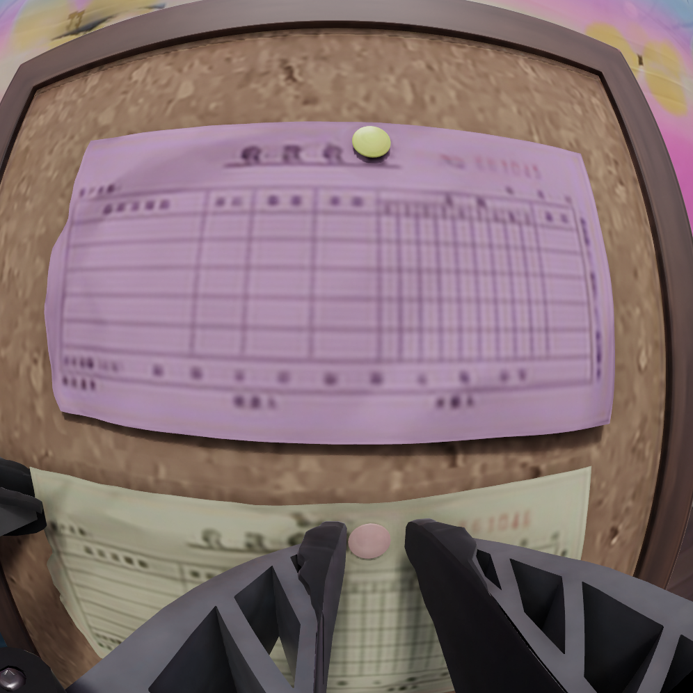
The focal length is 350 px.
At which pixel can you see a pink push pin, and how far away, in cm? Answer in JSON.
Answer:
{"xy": [367, 540], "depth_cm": 7.9}

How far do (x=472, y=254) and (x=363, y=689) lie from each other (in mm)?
138

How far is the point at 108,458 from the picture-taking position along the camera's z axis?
0.080 m

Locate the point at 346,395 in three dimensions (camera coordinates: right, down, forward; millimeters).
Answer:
(0, 11, 82)

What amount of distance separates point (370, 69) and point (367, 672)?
0.621 feet

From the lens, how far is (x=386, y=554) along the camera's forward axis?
0.267ft

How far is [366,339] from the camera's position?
8.2 centimetres

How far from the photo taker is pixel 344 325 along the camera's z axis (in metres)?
0.082

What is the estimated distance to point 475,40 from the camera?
0.089 meters

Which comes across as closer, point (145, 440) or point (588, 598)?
point (588, 598)

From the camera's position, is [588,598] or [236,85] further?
[236,85]

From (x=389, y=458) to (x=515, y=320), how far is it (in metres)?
0.047

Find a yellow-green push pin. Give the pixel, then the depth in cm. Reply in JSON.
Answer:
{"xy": [371, 145], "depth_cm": 8.3}

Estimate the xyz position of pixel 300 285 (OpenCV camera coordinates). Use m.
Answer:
(-0.011, -0.014, 0.082)

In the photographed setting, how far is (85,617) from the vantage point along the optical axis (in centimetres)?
7.4

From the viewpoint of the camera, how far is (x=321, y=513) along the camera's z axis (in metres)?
0.080

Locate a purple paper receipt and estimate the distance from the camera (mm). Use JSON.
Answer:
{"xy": [275, 300], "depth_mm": 82}

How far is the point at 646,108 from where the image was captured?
88 millimetres

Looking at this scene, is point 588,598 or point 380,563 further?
point 380,563

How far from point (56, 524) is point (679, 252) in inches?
8.94
